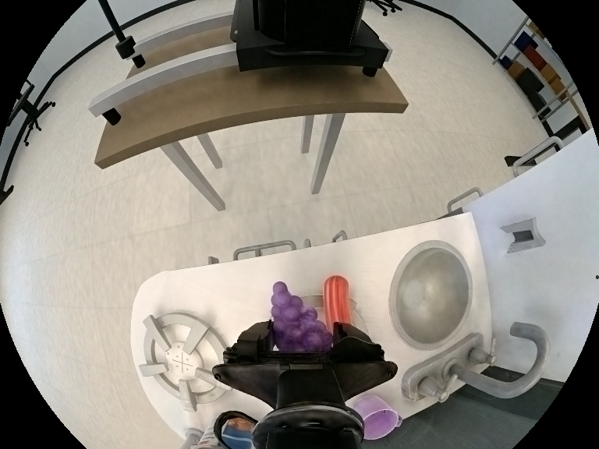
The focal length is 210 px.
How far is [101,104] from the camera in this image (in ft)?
0.468

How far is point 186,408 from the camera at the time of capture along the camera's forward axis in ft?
0.560

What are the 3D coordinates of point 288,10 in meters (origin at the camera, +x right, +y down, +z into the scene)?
(-0.008, -0.149, 0.095)

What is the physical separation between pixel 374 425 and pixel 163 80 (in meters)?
0.482

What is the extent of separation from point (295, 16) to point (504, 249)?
1.265 feet

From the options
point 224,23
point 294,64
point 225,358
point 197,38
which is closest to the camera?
point 225,358

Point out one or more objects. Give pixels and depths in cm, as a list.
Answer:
- spout (462, 374): 17.1 cm
- grey handle (238, 252): 38.4 cm
- tap handle (480, 358): 18.5 cm
- purple toy grapes (294, 327): 13.9 cm
- toy sink bowl (430, 321): 27.5 cm

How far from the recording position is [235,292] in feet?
0.783

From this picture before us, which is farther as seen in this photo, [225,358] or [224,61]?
[224,61]

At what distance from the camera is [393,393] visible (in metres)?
0.210

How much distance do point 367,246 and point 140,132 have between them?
0.310 m

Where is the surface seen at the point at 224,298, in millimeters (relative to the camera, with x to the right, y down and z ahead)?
(-91, 89, 236)

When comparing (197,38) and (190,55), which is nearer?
(190,55)

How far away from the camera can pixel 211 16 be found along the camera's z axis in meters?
0.188

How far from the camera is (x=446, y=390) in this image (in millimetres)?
156

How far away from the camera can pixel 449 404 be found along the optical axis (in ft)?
0.723

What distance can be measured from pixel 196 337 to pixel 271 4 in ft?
1.060

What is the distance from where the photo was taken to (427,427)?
191mm
